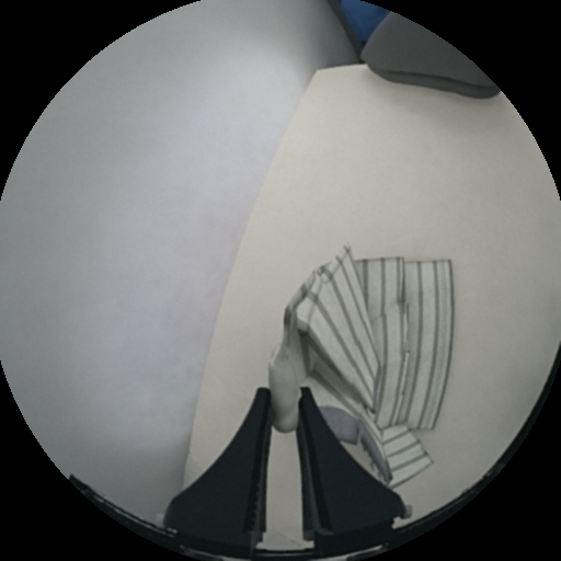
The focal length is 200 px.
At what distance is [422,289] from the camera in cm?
24.0

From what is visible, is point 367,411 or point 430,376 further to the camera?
point 430,376

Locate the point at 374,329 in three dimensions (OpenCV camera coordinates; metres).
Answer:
(0.114, 0.059, 0.222)

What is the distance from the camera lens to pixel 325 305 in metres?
0.128

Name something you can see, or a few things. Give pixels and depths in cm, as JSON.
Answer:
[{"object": "shirt", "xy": [395, 319], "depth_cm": 22.1}]

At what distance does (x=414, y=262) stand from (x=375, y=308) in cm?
11.1

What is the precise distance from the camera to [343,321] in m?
0.148

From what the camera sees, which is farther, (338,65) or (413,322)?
(338,65)

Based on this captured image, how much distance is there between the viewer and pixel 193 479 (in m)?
0.476

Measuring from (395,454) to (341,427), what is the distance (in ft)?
0.579

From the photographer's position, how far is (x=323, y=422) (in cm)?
6.2

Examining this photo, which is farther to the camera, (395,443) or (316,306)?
(395,443)

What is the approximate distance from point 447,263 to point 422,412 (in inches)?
9.02

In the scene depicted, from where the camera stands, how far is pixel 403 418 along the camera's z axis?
0.220 metres

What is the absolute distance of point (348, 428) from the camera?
123 millimetres

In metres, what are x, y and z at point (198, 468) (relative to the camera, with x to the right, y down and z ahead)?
(-0.296, 0.681, 0.456)

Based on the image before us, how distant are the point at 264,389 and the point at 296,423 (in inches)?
0.87

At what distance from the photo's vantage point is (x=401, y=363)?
0.724 feet
